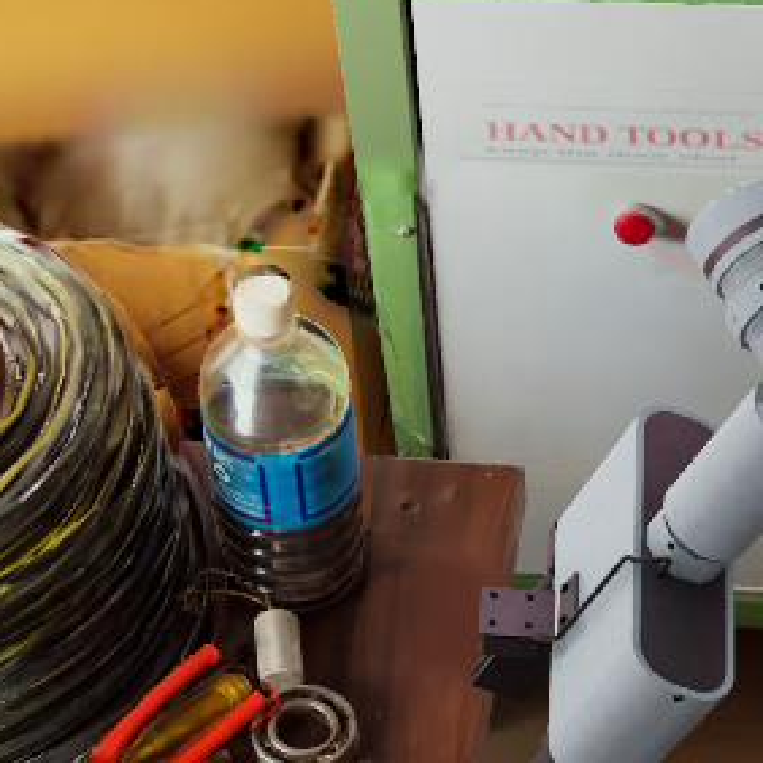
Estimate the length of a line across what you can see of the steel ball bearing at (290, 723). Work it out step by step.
Real size: about 5.6 cm
Opposite edges: (252, 723), (356, 723)
Size in pixels = 356 - 252 = 104 px
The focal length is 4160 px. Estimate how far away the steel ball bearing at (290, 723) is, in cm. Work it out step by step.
Distance from the camera = focal length * real size / size in pixels = 4160 * 5.6 / 104 = 224.0 cm
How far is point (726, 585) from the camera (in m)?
1.801
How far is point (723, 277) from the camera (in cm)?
173.1
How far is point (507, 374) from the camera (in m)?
2.814
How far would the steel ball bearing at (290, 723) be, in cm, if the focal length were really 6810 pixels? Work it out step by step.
Distance from the camera = focal length * real size / size in pixels = 6810 * 5.6 / 104 = 366.7 cm
